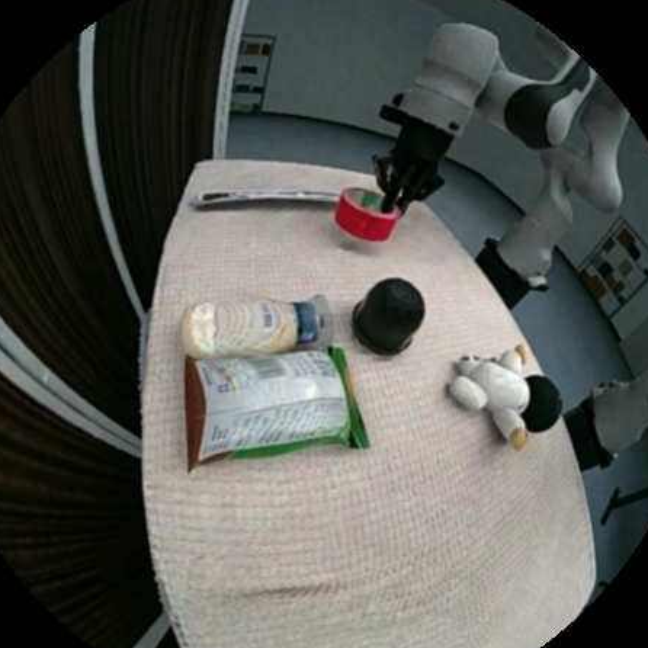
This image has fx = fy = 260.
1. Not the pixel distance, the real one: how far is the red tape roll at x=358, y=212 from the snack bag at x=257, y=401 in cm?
29.9cm
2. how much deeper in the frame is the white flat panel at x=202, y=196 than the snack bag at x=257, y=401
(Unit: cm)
20.0cm
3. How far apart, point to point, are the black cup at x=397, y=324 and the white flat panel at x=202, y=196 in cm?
37.1cm
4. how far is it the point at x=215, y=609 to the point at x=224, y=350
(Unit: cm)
23.6cm
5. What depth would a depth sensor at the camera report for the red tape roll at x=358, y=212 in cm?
36.1cm
